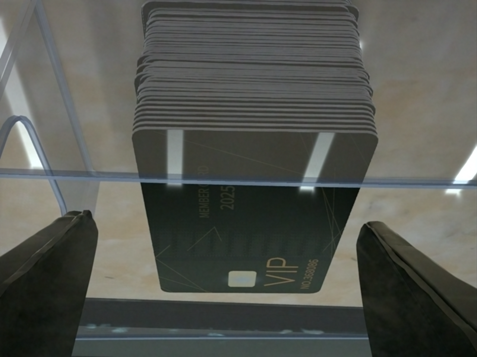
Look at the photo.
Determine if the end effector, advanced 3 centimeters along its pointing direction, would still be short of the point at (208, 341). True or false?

True.

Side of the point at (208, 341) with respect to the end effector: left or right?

left

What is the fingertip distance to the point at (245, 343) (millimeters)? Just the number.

254

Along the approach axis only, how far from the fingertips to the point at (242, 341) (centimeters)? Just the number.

5.3

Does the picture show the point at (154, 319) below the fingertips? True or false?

True.

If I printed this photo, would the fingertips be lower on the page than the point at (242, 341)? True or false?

False.

